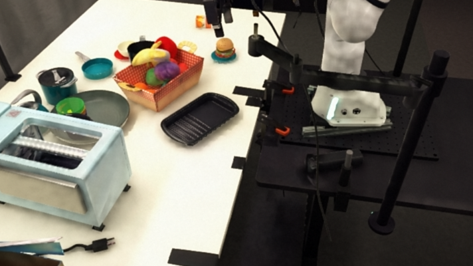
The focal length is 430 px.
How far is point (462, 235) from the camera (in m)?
1.966
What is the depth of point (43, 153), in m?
1.198
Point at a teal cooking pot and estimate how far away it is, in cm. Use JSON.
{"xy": [63, 77], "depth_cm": 141.5}
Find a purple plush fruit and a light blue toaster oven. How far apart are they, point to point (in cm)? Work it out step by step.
Purple plush fruit: pixel (165, 74), depth ≈ 143.3 cm
Light blue toaster oven: pixel (67, 171), depth ≈ 93.7 cm
Offset in the image plane ≈ 27.8 cm
Depth offset = 143.3 - 93.7 = 49.6 cm
Total distance = √(offset in the image plane² + depth offset²) = √(27.8² + 49.6²) = 56.9 cm
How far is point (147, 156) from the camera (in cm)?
126.0
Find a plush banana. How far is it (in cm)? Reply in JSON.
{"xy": [141, 57], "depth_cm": 142.7}
